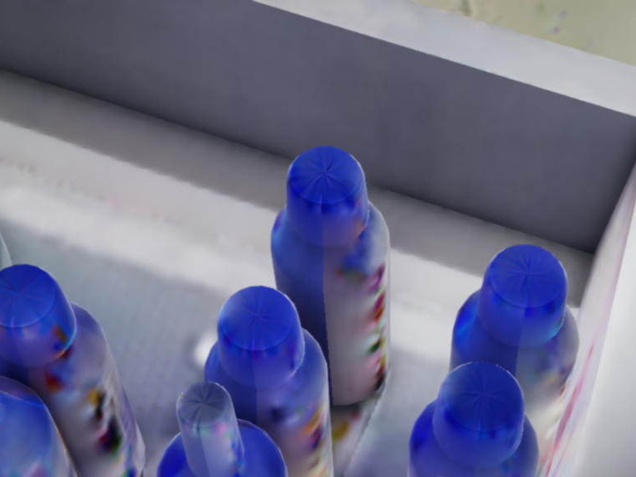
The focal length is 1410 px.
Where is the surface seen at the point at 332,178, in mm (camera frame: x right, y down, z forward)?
(3, -11, 266)

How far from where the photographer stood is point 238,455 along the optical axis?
0.799 ft

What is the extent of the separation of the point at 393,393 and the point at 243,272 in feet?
0.162

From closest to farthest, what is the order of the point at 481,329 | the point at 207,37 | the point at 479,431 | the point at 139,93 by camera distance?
1. the point at 479,431
2. the point at 481,329
3. the point at 207,37
4. the point at 139,93

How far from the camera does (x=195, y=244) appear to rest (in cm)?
35.7

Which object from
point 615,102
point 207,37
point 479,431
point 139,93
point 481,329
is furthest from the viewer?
point 139,93

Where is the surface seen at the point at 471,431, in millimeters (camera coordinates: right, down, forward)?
(26, 33, 241)

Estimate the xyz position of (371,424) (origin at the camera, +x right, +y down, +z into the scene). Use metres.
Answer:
(0.013, 0.044, 0.331)

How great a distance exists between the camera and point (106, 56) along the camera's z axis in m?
0.368

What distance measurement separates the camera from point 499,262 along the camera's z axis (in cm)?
25.5

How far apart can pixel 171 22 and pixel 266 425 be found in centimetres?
12.4

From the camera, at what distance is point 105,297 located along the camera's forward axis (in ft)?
1.148

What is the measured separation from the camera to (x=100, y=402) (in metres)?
0.282

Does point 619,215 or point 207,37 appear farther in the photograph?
point 207,37

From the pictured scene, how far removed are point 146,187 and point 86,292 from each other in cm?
3.3

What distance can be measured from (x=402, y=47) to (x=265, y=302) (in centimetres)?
9.6

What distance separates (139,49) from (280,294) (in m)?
0.127

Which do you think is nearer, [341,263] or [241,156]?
[341,263]

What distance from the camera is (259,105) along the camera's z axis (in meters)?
0.359

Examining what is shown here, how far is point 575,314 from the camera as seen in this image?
13.51 inches

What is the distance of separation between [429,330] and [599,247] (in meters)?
0.046

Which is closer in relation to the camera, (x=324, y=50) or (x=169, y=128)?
(x=324, y=50)

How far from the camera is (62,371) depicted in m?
0.269
